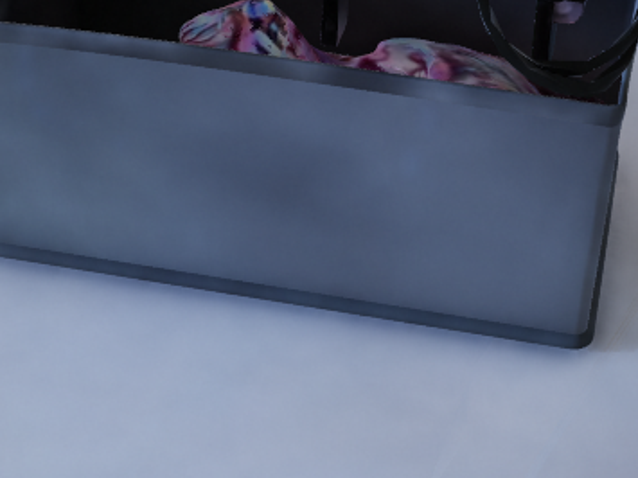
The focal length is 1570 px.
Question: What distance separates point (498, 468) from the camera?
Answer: 25.2 inches.

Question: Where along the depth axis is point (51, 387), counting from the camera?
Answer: 26.4 inches.

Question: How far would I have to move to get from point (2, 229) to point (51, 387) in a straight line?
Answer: 3.5 inches.

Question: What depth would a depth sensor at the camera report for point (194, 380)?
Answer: 26.6 inches.

